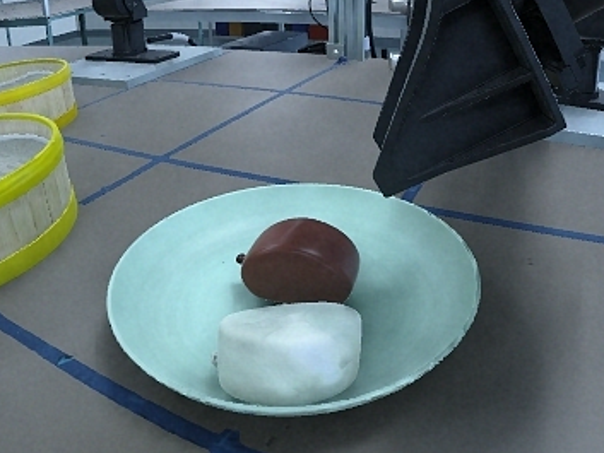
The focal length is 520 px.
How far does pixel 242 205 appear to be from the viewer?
351 millimetres

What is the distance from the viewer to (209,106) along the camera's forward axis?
2.066ft

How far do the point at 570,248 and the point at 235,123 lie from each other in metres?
0.381

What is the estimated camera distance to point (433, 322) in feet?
0.841

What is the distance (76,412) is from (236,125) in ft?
1.302

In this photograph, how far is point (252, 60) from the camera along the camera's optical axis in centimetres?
85.8

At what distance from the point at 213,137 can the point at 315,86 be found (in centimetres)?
22.0

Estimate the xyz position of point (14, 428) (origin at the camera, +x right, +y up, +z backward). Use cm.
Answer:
(-13.8, -10.0, -21.1)

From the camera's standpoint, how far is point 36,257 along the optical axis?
1.085 feet

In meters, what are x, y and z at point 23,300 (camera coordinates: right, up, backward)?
(-0.178, -0.051, -0.297)

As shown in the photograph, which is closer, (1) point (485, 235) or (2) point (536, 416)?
(2) point (536, 416)

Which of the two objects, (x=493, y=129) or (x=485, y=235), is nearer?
(x=493, y=129)

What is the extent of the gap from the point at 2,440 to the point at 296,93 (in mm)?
557

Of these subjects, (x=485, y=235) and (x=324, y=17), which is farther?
(x=324, y=17)

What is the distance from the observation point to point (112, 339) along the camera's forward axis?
26.9 cm

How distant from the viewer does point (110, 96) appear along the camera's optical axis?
70.2 cm

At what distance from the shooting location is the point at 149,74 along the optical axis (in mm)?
764
